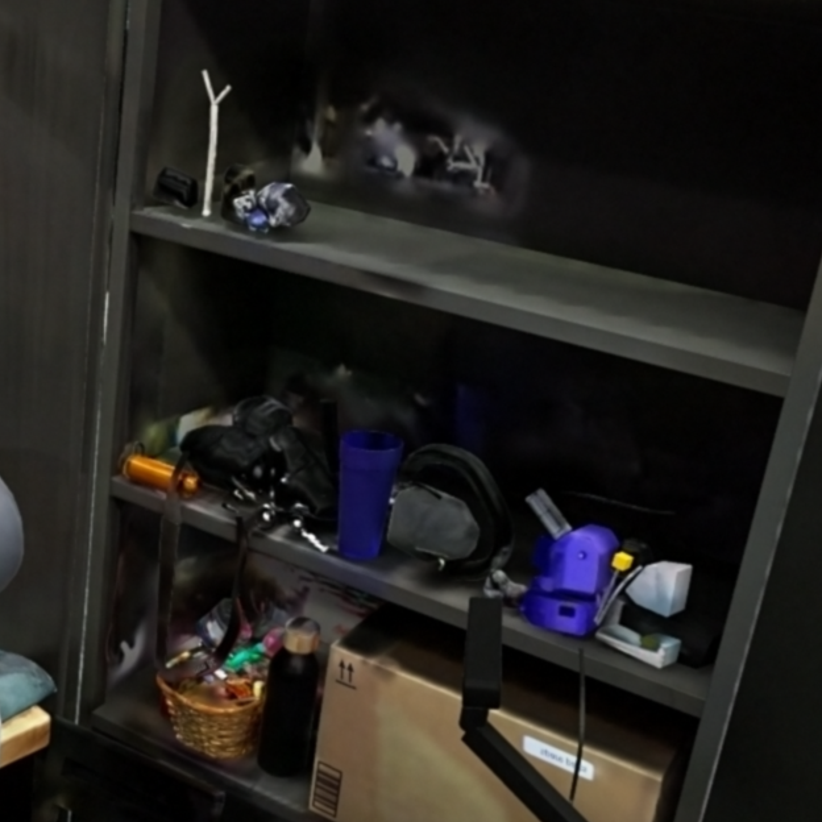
> Tell me how long the black flask at pixel column 289, row 663 is, end to end. Give it in feet. Reply in plain English.
Along its longest axis, the black flask at pixel column 289, row 663 measures 0.8 ft.
> How far is the headphones at pixel column 440, row 528 from me, looking through this camera in feet? Reply in plain English.
From the viewpoint of this photo, the headphones at pixel column 440, row 528 is 4.6 ft away.
> Depth reading at the blue tumbler at pixel column 357, row 511 in feet? Reply in plain English.
The blue tumbler at pixel column 357, row 511 sits 4.8 ft from the camera.
